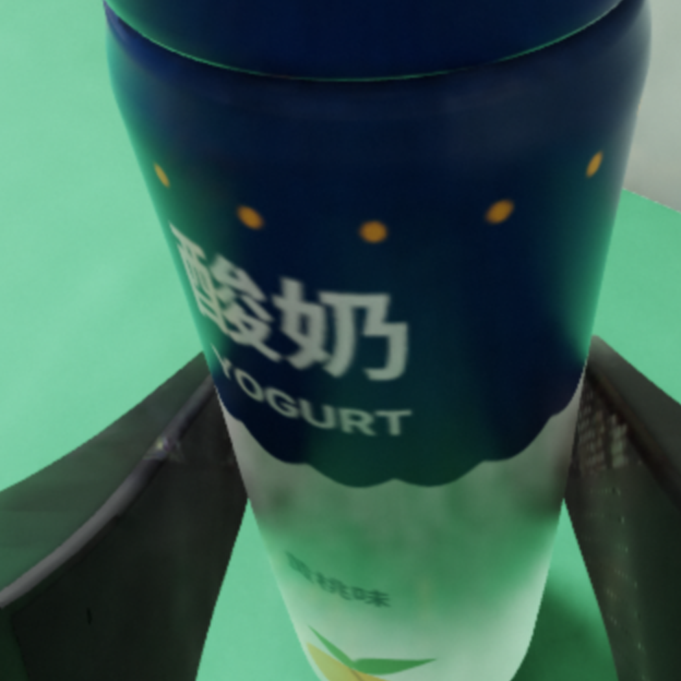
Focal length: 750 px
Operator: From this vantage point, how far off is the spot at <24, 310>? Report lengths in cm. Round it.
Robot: Relative to the camera, the spot at <24, 310> sits at a depth of 23 cm.
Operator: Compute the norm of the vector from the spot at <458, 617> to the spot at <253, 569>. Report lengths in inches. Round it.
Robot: Going straight from the spot at <458, 617> to the spot at <253, 569> covers 3 in.
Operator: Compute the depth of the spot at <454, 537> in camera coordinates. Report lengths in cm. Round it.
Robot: The spot at <454, 537> appears at a camera distance of 9 cm.
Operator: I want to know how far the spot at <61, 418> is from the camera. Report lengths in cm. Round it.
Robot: Along the camera's viewing axis, the spot at <61, 418> is 21 cm out.
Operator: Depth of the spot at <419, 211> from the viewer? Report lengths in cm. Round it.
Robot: In this image, the depth of the spot at <419, 211> is roughly 5 cm.
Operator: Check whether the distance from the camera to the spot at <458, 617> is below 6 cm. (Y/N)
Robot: N
